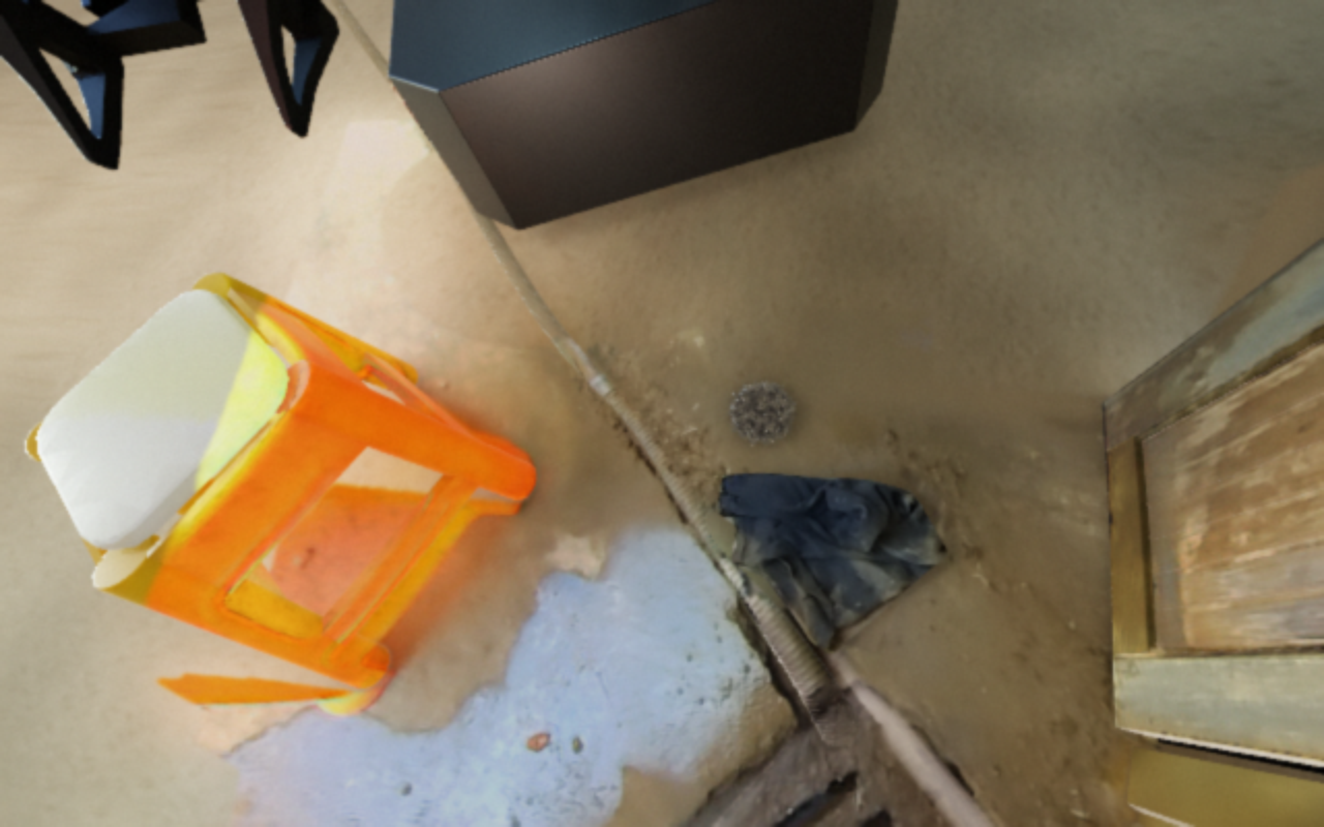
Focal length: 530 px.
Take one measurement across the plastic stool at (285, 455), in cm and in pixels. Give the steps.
True span ≈ 33.3 cm
Edges: (159, 612), (374, 346)
Span in pixels = √((374 − 159)² + (612 − 346)²) = 342 px
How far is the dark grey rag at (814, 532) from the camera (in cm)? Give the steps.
True span ≈ 14.7 cm
Edges: (763, 577), (874, 481)
Span in pixels = √((874 − 763)² + (577 − 481)²) = 147 px
Distance = focal length × true span / span in pixels = 530 × 14.7 / 147 = 53.0 cm
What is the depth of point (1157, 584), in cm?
43.4
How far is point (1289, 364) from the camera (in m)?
0.354
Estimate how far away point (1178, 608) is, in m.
0.407
